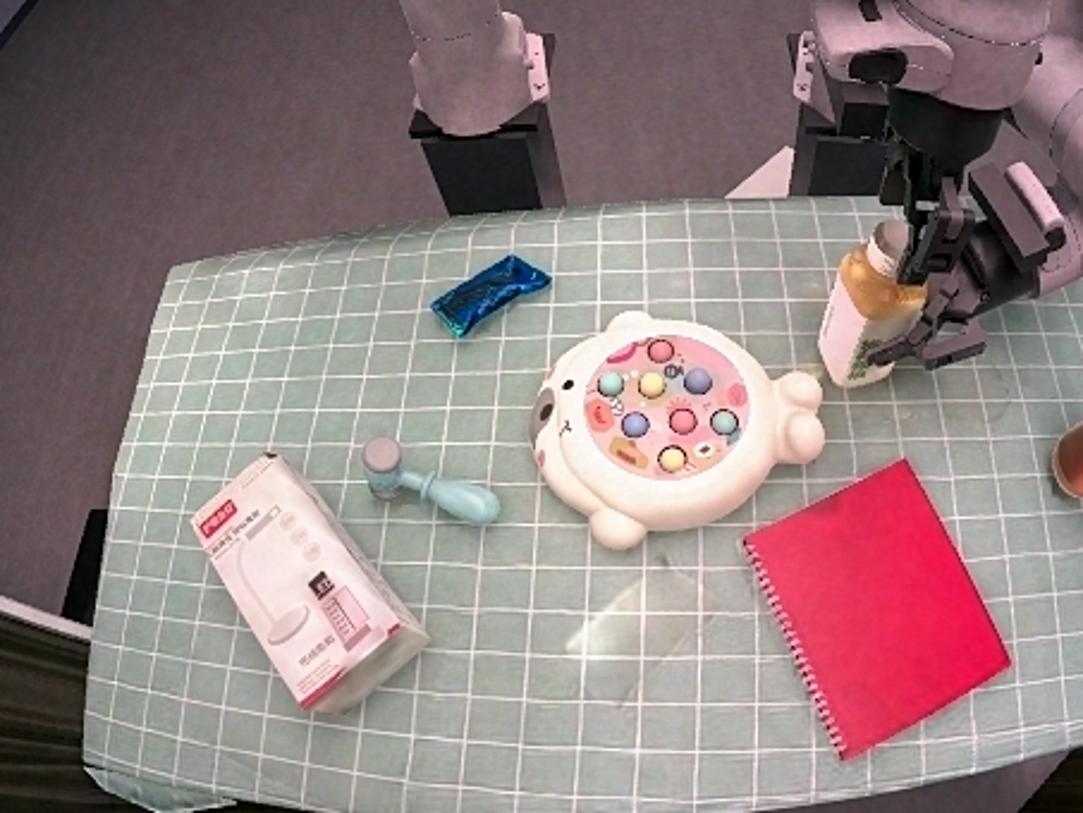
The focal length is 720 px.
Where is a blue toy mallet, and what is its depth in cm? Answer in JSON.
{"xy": [383, 477], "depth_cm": 61.9}
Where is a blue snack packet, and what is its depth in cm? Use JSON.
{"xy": [510, 285], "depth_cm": 72.6}
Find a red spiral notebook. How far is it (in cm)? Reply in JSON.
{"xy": [888, 596], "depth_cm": 53.5}
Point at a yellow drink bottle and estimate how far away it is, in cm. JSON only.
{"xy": [866, 307], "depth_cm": 51.3}
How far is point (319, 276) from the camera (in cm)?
80.9
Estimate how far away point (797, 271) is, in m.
0.701
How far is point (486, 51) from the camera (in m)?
0.774
